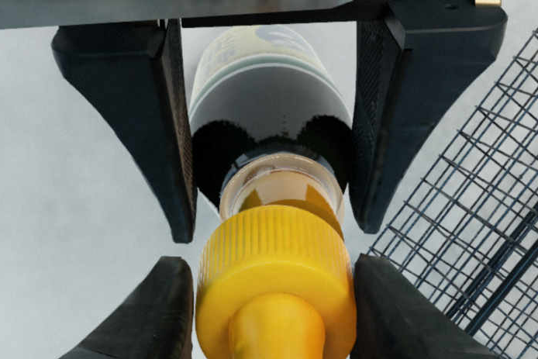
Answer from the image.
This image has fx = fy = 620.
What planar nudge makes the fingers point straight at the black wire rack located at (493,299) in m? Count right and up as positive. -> 0.076, -0.050
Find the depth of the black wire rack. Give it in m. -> 0.208
